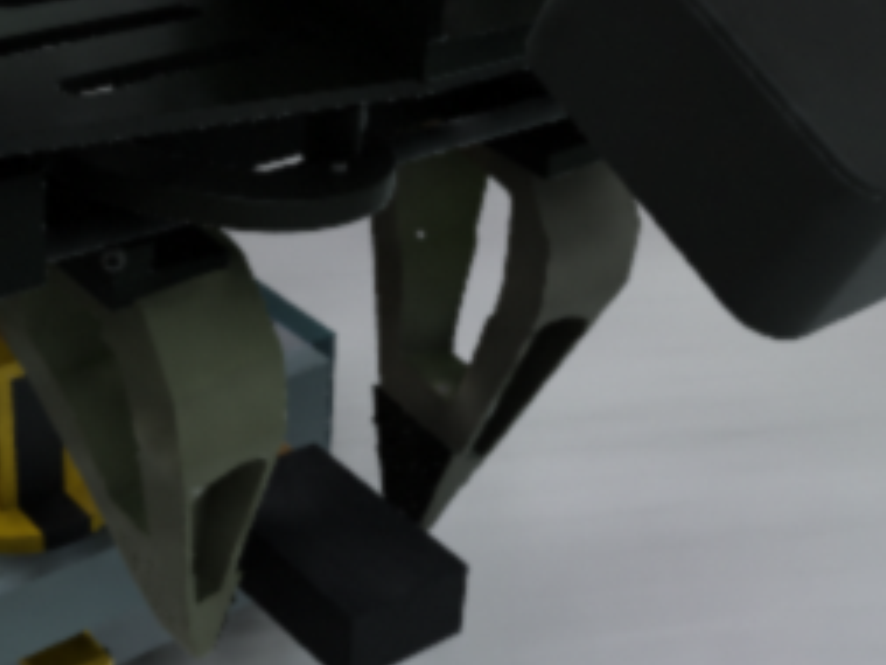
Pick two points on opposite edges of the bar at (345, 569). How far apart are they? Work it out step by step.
True size ≈ 2.9 cm
Opposite edges: (293, 636), (396, 507)
Size in pixels = √((396 - 293)² + (636 - 507)²) = 165 px
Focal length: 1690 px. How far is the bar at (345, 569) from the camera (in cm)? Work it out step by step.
Depth = focal length · true size / size in pixels = 1690 · 2.9 / 165 = 29.7 cm
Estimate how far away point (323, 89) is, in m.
0.215
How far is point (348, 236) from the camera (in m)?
0.733
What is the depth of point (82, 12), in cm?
22.9
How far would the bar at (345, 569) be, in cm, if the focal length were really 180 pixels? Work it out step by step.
Depth = focal length · true size / size in pixels = 180 · 2.9 / 165 = 3.2 cm
